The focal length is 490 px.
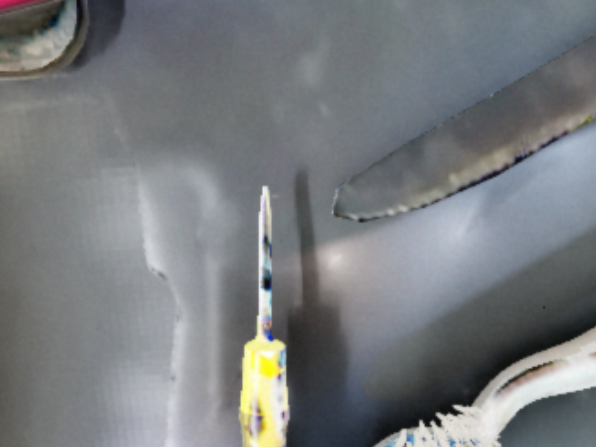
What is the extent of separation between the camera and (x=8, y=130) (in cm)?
11.5

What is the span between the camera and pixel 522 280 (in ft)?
0.411

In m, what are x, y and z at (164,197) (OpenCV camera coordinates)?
(-0.033, -0.006, 0.118)

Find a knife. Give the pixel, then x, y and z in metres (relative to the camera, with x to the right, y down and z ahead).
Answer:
(565, 88), at (0.060, -0.030, 0.115)

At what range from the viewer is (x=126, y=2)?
11.2 cm

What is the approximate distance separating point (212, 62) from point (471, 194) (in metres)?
0.070

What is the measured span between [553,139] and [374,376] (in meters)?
0.072

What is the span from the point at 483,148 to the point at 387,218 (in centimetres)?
2.7

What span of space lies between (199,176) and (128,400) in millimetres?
63

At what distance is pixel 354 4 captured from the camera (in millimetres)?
115

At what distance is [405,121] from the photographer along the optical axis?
0.119 m

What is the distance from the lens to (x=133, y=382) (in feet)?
0.407

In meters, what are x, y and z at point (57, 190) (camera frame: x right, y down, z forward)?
(-0.059, -0.008, 0.117)

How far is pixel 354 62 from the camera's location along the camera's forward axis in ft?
0.382

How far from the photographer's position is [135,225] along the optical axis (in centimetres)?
11.9
